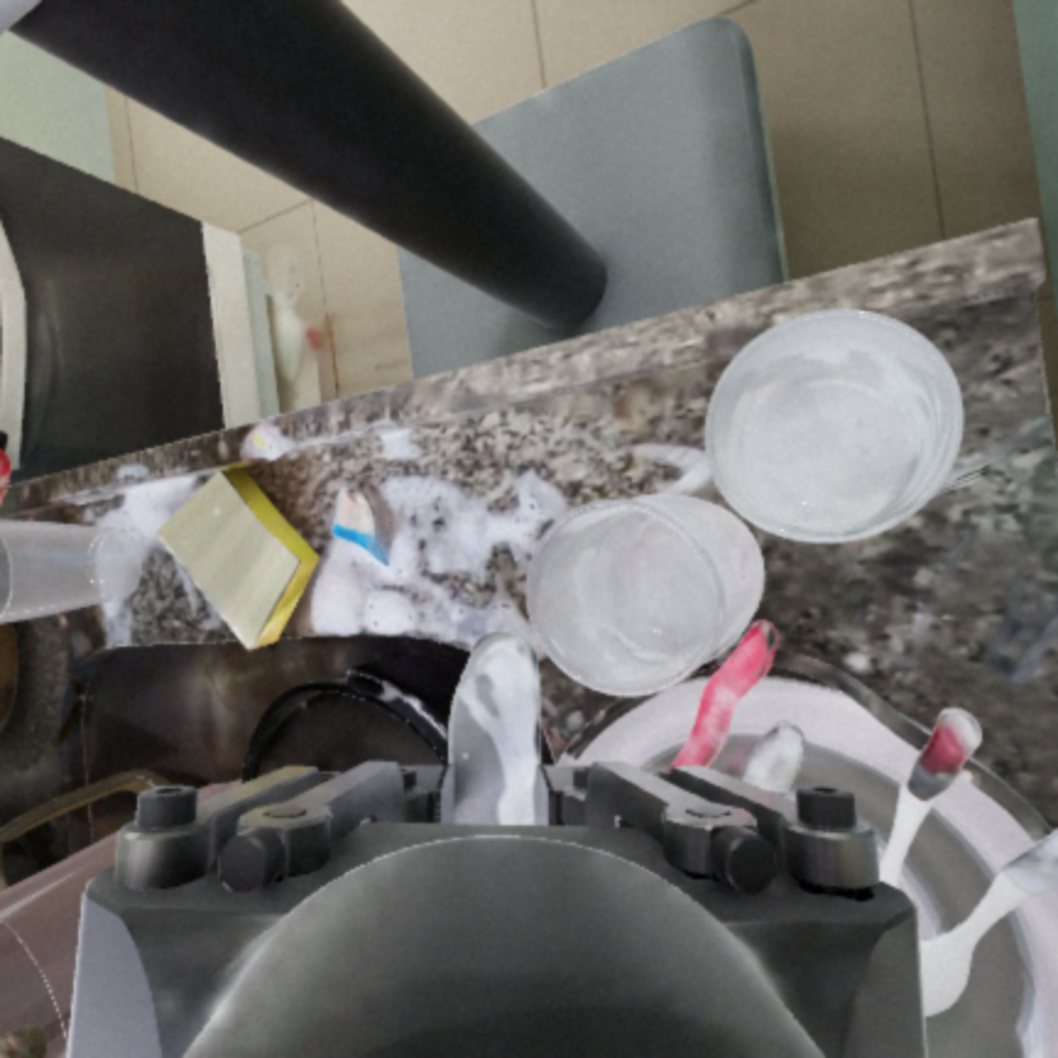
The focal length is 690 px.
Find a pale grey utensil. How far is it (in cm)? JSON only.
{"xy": [946, 975], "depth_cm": 27.0}
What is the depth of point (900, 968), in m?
0.070
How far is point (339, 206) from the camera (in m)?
0.581
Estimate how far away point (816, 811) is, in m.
0.079
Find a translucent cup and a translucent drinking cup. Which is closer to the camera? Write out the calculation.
Translucent cup: pixel (794, 437), depth ≈ 27.4 cm
Translucent drinking cup: pixel (106, 564), depth ≈ 48.8 cm
Depths: 27.4 < 48.8
Closer: translucent cup
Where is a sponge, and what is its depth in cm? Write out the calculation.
Position in the image: (255, 579)
Edge pixels: (202, 594), (286, 521)
Span in pixels = sqrt((286 - 202)^2 + (594 - 521)^2) = 111 px
True span ≈ 7.5 cm
Depth = focal length * true span / span in pixels = 690 * 7.5 / 111 = 46.6 cm
